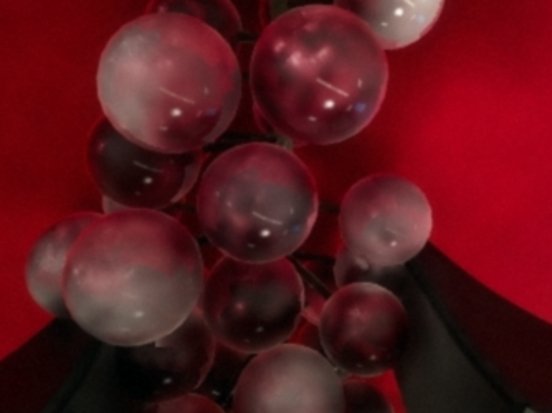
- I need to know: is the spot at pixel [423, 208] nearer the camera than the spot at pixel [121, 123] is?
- No
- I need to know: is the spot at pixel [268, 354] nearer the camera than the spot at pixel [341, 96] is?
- No
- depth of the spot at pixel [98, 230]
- About 67mm
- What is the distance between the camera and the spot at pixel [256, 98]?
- About 65mm
